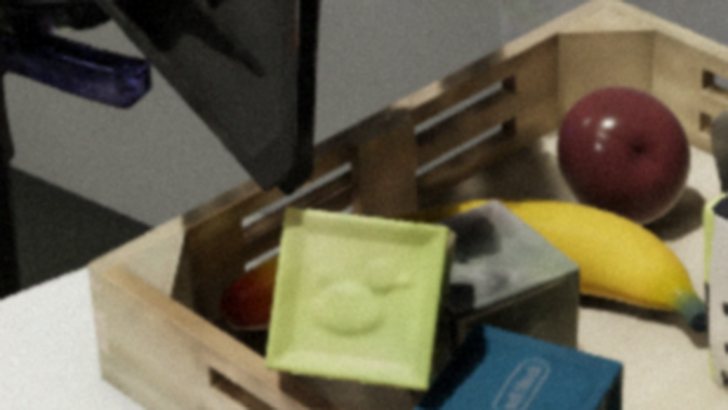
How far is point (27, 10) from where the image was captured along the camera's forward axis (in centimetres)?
107.9

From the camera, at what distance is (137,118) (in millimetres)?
2145

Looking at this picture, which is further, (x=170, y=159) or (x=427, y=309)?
(x=170, y=159)

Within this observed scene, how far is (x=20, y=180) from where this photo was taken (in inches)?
91.13

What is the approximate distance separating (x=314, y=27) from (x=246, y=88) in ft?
0.28

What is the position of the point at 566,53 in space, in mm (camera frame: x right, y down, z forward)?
(86, -64, 937)

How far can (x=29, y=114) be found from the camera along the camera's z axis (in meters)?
2.25

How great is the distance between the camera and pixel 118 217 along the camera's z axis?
7.358 feet

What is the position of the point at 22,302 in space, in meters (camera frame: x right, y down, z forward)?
(-0.135, 0.039, 0.874)

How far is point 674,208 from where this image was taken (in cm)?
90.4

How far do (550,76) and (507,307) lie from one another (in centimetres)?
18.9

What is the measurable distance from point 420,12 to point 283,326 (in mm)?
1145

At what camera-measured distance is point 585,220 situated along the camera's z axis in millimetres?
840

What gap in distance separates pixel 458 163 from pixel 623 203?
0.278 feet

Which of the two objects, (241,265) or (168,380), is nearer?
(168,380)

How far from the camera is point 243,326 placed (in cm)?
82.3

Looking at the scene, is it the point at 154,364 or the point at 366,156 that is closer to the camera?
the point at 154,364

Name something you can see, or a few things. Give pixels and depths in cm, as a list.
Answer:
- dark brown toy fruit (649, 168): 86.5 cm
- green cube (347, 288): 71.7 cm
